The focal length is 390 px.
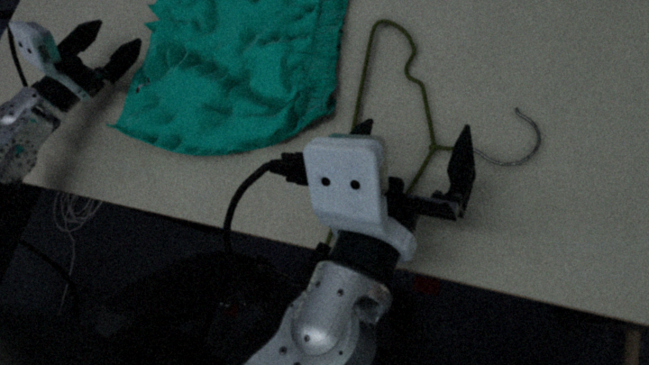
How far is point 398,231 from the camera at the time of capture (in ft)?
0.868

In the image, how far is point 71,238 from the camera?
1.664m

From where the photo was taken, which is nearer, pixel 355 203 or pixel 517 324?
pixel 355 203

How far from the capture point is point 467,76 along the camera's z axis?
386mm

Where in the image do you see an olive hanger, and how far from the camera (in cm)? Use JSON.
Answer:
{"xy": [359, 97], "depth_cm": 41.5}

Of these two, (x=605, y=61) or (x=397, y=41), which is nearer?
(x=605, y=61)

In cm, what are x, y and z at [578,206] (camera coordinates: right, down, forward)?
(20.6, 2.0, 31.4)

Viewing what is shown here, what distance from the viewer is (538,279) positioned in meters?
0.308

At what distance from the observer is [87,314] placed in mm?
1504

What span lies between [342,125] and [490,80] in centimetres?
15.3

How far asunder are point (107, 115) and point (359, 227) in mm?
493

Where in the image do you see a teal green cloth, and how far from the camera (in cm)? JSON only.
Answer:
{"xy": [225, 101], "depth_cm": 48.0}

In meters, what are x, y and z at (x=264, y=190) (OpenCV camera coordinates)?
(-0.067, 0.009, 0.434)

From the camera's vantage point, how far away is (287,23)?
18.73 inches

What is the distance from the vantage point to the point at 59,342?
1.129ft

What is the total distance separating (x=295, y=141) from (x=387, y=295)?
232 millimetres

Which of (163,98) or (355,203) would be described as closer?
(355,203)

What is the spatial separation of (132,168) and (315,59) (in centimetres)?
28.8

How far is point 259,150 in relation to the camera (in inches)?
17.91
